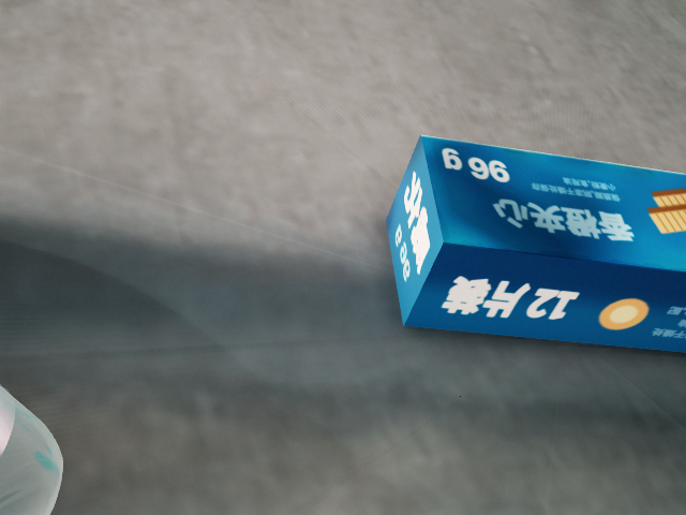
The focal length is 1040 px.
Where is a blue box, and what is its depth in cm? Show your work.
Location: (455, 199)
Endpoints: (530, 337), (548, 153)
Span in pixels = √((548 - 530)² + (337 - 153)²) = 185 px
Actual span ≈ 6.8 cm
Distance = focal length × actual span / span in pixels = 1040 × 6.8 / 185 = 38.2 cm
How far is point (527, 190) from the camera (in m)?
0.37
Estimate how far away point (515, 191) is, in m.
0.37
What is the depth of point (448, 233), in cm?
34.2
